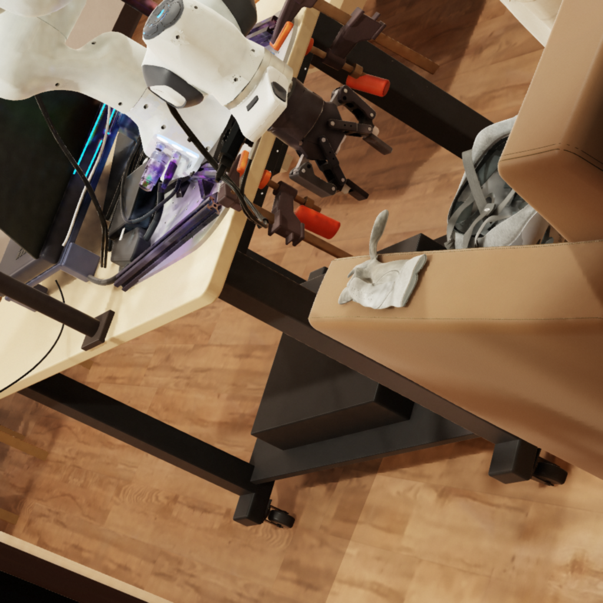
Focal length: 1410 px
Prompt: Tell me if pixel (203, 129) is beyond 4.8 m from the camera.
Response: No

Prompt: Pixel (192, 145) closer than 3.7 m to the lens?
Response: Yes

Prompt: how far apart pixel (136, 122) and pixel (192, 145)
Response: 0.10 m

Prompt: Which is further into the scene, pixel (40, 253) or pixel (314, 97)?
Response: Pixel (40, 253)

